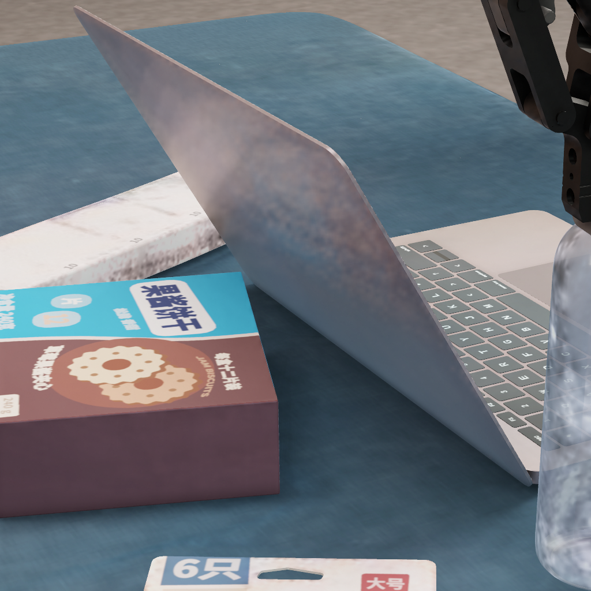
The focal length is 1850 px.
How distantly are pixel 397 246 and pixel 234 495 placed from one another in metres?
0.314

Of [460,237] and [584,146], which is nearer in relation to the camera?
[584,146]

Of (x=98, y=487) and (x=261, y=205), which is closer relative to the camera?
(x=98, y=487)

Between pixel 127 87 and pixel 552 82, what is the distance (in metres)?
0.397

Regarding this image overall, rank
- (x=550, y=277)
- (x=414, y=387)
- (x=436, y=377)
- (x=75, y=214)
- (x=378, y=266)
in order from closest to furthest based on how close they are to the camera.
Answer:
1. (x=378, y=266)
2. (x=436, y=377)
3. (x=414, y=387)
4. (x=550, y=277)
5. (x=75, y=214)

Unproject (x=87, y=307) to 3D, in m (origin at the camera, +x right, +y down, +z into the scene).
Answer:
(-0.108, 0.006, 0.965)

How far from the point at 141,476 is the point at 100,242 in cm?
28.8

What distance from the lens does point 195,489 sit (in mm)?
869

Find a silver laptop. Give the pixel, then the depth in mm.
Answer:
[307, 226], 883 mm

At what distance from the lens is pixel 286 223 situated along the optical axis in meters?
0.917

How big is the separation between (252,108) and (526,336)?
0.264 m

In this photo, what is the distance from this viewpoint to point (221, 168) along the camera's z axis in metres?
0.957

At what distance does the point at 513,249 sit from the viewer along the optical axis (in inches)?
44.89

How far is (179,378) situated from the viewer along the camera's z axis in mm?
882

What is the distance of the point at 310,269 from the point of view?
0.945 m

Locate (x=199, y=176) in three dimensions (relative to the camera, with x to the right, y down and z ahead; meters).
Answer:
(-0.053, -0.066, 1.022)

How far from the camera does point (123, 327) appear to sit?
0.940m

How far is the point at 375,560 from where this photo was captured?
2.683ft
